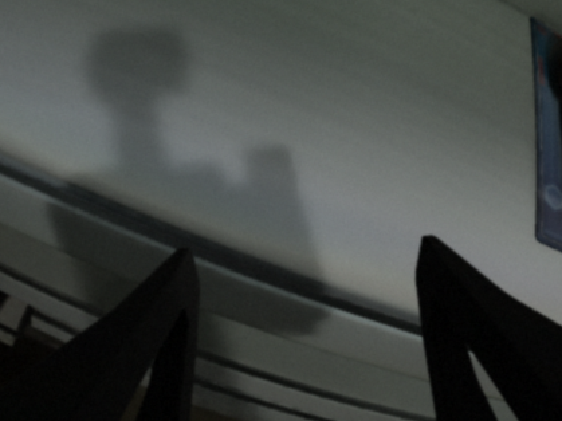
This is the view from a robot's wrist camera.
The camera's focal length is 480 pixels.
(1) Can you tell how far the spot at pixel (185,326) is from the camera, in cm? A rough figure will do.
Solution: approximately 11cm
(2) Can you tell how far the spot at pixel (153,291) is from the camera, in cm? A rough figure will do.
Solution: approximately 9cm
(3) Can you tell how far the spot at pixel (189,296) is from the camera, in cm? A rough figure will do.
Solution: approximately 11cm
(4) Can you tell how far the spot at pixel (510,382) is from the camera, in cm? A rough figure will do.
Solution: approximately 6cm
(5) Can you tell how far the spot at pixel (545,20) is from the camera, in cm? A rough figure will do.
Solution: approximately 35cm
